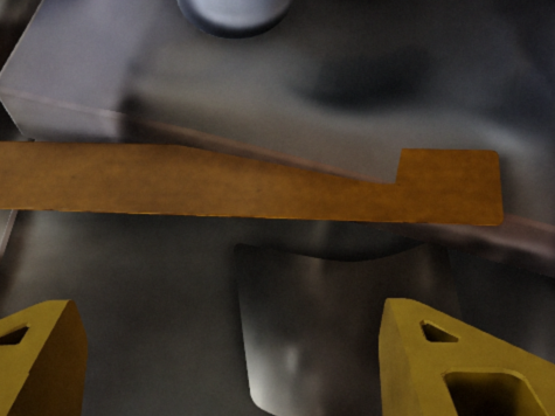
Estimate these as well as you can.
Q1. need distance the orange ruler at pixel (467, 200) to the spot at (209, 94)
a. 9 cm
b. 5 cm
c. 2 cm
d. 1 cm
A1. a

Q2. Distance, the spot at (463, 103) to the spot at (307, 257)?
a. 7 cm
b. 5 cm
A2. a

Q3. How far from the camera would you say the spot at (463, 103) is?
a. 33 cm
b. 21 cm
A3. b

Q4. How far from the camera would you say the orange ruler at pixel (467, 200) is?
a. 3 cm
b. 10 cm
c. 6 cm
d. 19 cm
A4. d

Q5. How far back from the lens is the spot at (485, 414)?
a. 9 cm
b. 14 cm
A5. a

Q6. distance camera the spot at (60, 125)
a. 7 cm
b. 10 cm
c. 15 cm
d. 22 cm
A6. d

Q7. What is the distance between the camera and the spot at (209, 94)?
a. 15 cm
b. 29 cm
c. 21 cm
A7. c

